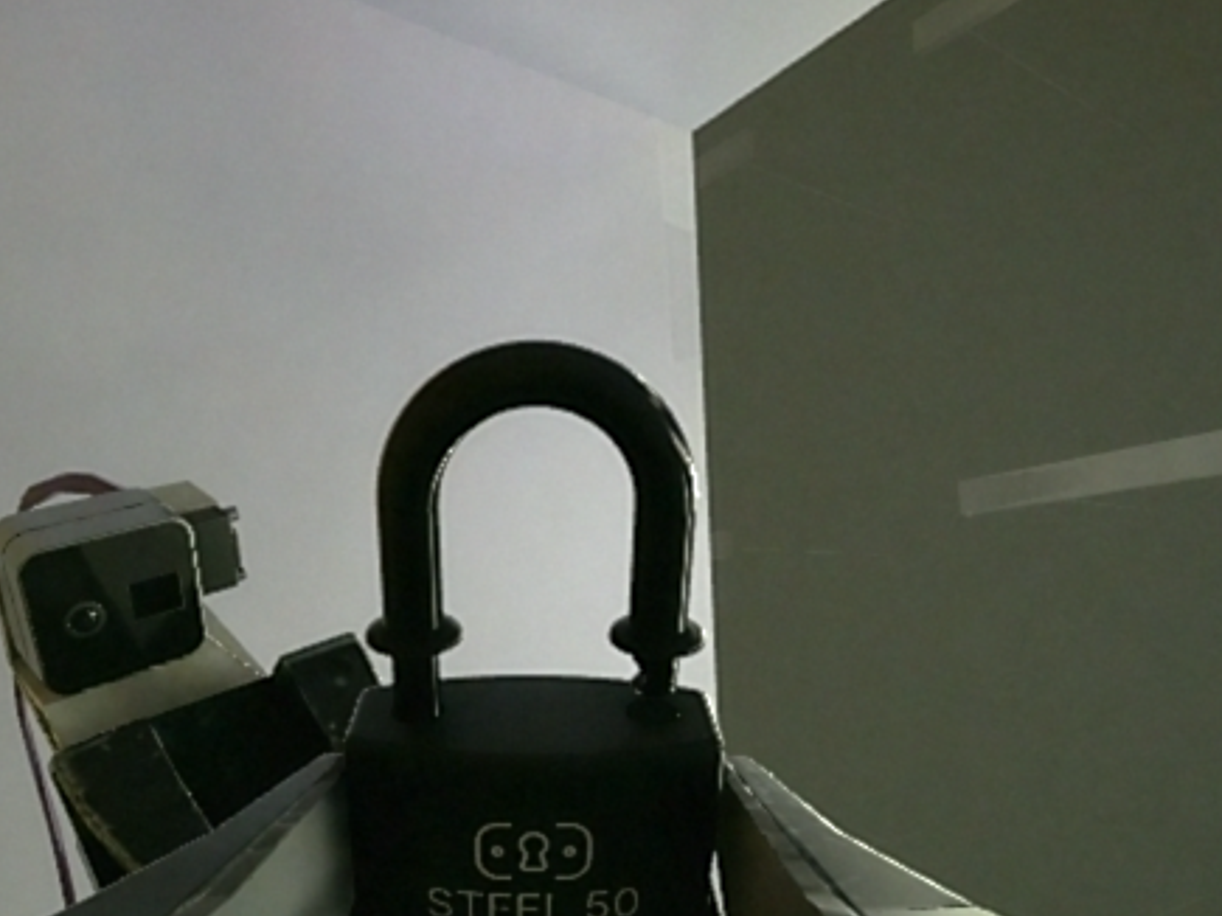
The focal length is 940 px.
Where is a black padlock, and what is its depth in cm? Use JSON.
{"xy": [546, 819], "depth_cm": 12.8}
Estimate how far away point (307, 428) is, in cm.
69.1
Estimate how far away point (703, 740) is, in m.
0.13
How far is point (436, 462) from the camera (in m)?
0.12
